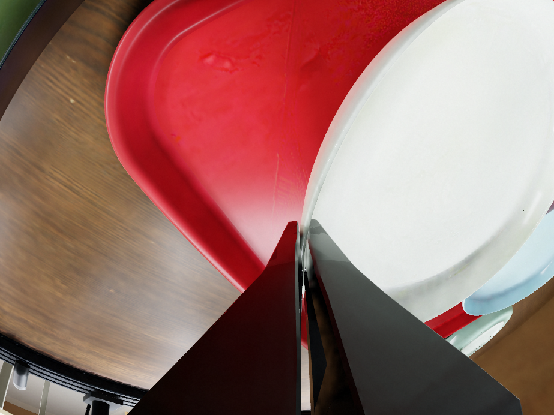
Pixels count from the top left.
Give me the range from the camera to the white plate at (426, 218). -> ~4.9 inches
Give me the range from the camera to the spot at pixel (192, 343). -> ~8.9 inches
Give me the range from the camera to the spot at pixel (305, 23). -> ~3.8 inches
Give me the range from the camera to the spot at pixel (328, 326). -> ~1.7 inches
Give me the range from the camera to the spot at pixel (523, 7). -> ~2.4 inches
